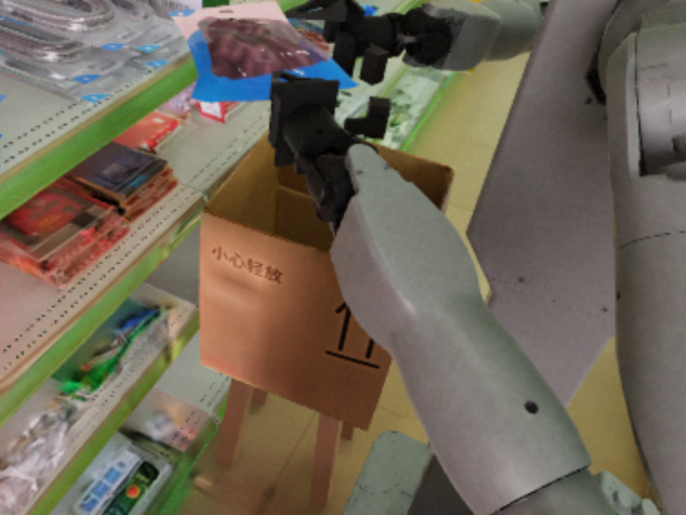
1. Looking at this photo, what's the depth of the brown stool located at 333,432, in cm?
158.1
2. Which one's nearer, the plastic packet located at 237,70 or the surface at 659,290?
surface at 659,290
3. Along the viewing direction, how far away is the surface at 352,55, in cm?
92.4
4. What depth would a depth sensor at the camera report for the surface at 332,272, in cm?
119.2
5. Does the surface at 654,281 fall at a range of less than 26cm from the camera? Reply YES or NO.
NO.
6. How far is the surface at 313,373 from me, looking through this camera, in cm?
136.7
